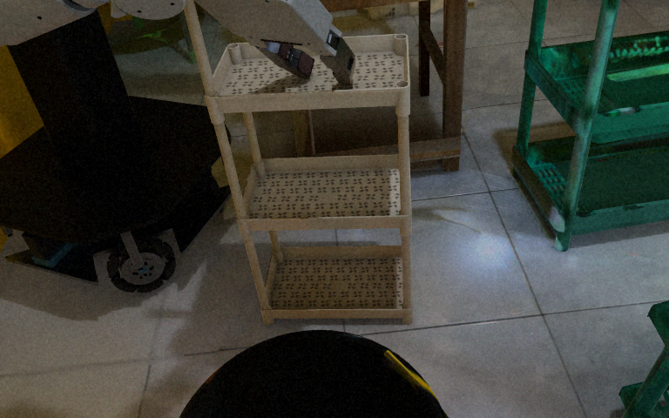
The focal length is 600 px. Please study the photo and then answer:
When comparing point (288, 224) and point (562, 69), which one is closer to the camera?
point (288, 224)

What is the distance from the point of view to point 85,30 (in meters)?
1.19

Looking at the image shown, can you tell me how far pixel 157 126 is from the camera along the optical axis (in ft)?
4.87

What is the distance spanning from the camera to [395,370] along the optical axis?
64.1cm

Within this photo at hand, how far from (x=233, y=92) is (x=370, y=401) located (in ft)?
1.85

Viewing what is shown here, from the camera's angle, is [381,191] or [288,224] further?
[381,191]

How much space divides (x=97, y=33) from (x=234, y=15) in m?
0.55

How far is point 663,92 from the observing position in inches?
52.05

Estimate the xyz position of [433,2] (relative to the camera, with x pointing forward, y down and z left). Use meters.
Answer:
(2.423, -0.835, -0.399)

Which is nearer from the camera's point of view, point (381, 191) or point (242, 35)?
point (242, 35)

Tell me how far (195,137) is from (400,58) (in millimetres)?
599

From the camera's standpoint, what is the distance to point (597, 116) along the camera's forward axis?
3.784 ft

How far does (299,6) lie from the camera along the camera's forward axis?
73.0 cm

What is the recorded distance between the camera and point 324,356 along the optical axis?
2.231 feet

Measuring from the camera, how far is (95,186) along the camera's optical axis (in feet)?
4.31

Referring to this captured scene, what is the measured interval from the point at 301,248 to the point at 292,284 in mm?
91

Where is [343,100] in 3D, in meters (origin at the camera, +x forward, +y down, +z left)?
(0.925, -0.167, -0.014)
